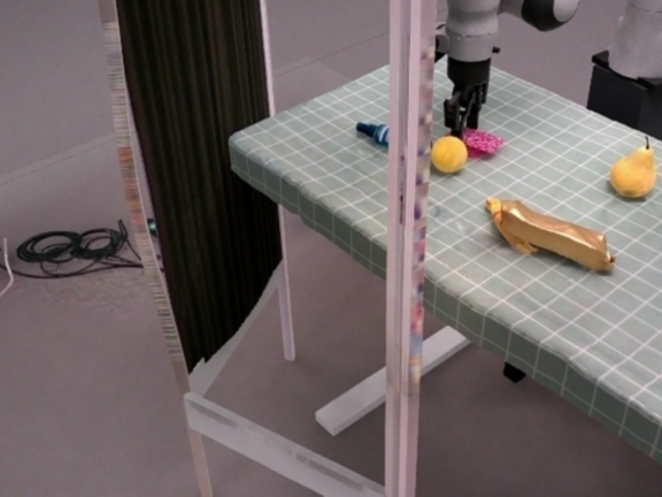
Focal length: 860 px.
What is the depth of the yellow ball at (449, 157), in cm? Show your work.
Actual span: about 6.1 cm
Endpoints: (449, 137), (449, 172)
Span in pixels = 172 - 137 = 35 px
Distance from the camera = focal length * actual span / span in pixels = 860 * 6.1 / 35 = 149.9 cm
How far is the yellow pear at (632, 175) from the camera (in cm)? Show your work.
Actual span: about 7.9 cm
Endpoints: (616, 190), (653, 158)
Span in pixels = sqrt((653 - 616)^2 + (190 - 158)^2) = 49 px
Distance from the camera = focal length * actual span / span in pixels = 860 * 7.9 / 49 = 138.7 cm
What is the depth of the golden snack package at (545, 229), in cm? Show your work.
Actual span: about 18.4 cm
Endpoints: (501, 210), (615, 259)
Span in pixels = sqrt((615 - 501)^2 + (259 - 210)^2) = 124 px
Distance from the camera = focal length * actual span / span in pixels = 860 * 18.4 / 124 = 127.6 cm
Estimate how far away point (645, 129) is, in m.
1.838
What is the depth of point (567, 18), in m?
1.397
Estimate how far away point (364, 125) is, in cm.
160.9
